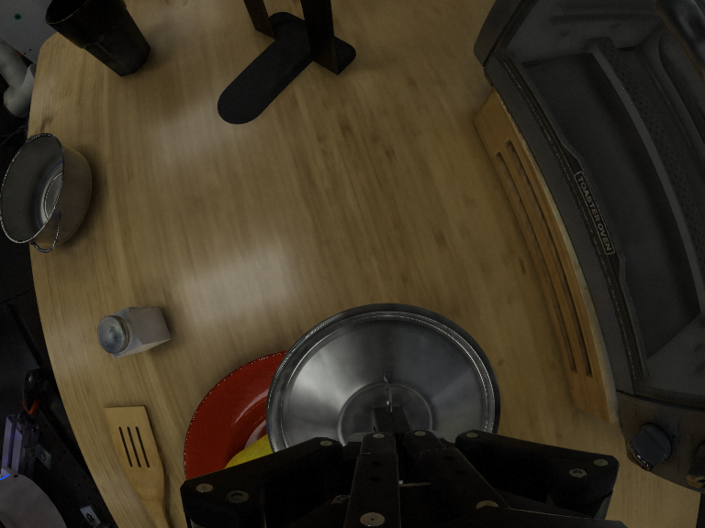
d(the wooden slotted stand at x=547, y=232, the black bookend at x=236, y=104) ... 31.2 centimeters
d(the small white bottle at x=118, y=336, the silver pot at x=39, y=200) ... 25.2 centimeters
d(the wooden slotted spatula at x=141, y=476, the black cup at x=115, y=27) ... 46.3 centimeters
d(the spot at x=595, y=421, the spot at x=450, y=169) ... 30.1 centimeters
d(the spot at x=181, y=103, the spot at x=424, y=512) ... 39.5 centimeters
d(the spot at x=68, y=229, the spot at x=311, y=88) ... 29.5 centimeters
